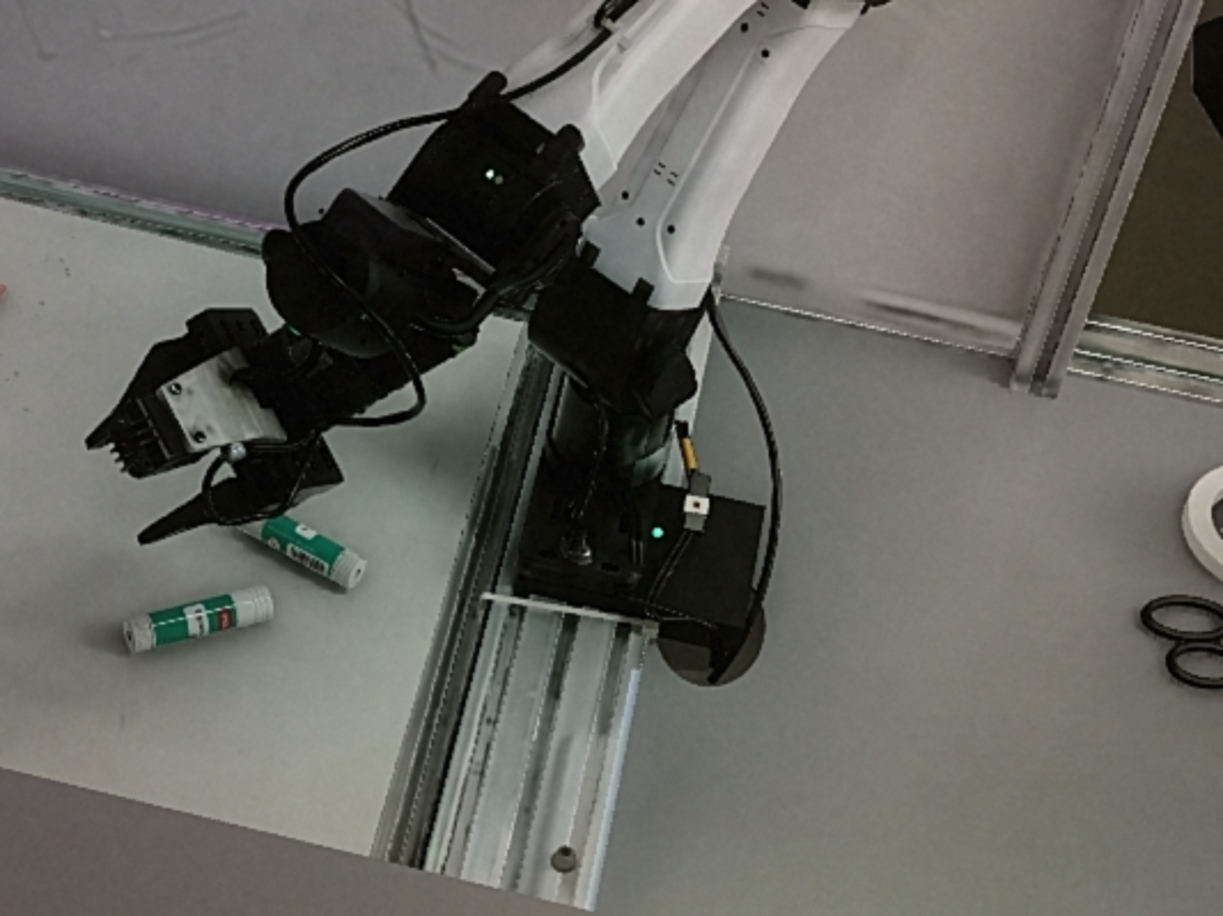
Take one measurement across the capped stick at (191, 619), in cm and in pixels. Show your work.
Physical size ~ 6.4 cm
Endpoints: (126, 636), (238, 608)
Size in pixels = sqrt((238 - 126)**2 + (636 - 608)**2) = 115 px
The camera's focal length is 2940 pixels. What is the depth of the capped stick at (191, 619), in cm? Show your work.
Distance = focal length * physical size / size in pixels = 2940 * 6.4 / 115 = 163.6 cm
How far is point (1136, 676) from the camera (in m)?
1.678
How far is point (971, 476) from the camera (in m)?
1.775
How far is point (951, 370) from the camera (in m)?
1.838
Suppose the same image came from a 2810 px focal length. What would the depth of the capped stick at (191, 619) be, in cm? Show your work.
Distance = focal length * physical size / size in pixels = 2810 * 6.4 / 115 = 156.4 cm
